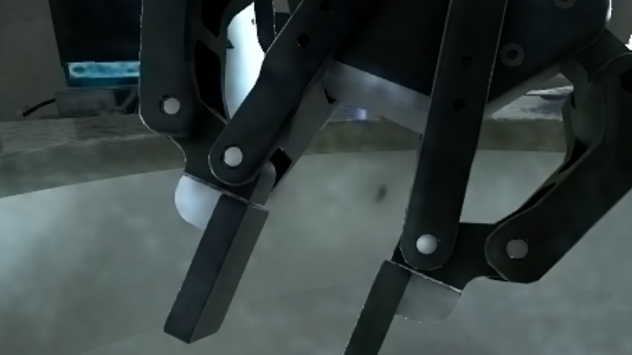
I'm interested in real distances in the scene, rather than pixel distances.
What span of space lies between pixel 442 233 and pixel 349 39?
49 millimetres

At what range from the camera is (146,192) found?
0.260 metres

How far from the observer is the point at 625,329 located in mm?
233

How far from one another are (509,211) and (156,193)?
0.196 metres

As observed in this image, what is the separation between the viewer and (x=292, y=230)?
0.935 feet

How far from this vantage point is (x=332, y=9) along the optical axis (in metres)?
0.115

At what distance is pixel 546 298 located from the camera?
0.257 metres

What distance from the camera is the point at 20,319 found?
0.691ft

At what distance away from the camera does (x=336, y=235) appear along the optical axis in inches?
11.38

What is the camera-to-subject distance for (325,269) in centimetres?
28.0

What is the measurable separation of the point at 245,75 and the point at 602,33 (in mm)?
471

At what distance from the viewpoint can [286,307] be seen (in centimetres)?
26.4

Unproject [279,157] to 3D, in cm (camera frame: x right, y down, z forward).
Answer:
(-0.9, -0.4, 13.9)

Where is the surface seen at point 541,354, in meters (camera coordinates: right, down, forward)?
(0.116, 0.092, 0.240)

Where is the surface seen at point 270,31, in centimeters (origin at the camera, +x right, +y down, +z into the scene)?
(-8.9, -29.2, 108.8)

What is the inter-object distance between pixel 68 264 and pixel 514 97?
20.4 centimetres
